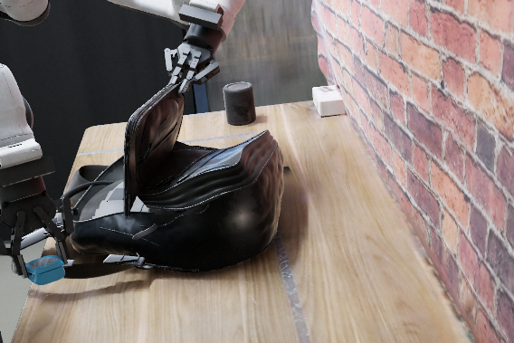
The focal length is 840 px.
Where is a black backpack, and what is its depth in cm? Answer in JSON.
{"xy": [214, 220], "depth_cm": 154.6}
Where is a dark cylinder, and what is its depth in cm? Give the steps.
Location: (234, 102)
Edges: (237, 82), (241, 125)
Size in pixels = √((241 - 237)² + (125 - 82)²) = 43 px
Actual size ≈ 12.4 cm
Depth = focal length · actual size / size in pixels = 840 · 12.4 / 43 = 242.2 cm
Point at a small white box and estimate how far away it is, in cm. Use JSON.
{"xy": [327, 106], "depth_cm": 232.0}
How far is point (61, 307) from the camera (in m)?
1.51
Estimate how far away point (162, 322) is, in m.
1.43
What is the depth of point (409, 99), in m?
1.61
